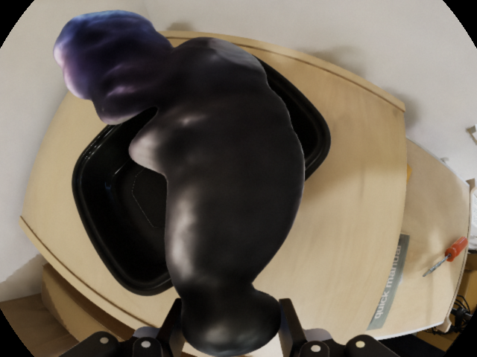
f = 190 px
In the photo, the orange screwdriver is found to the right of the gripper.
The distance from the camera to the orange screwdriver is 163 mm.
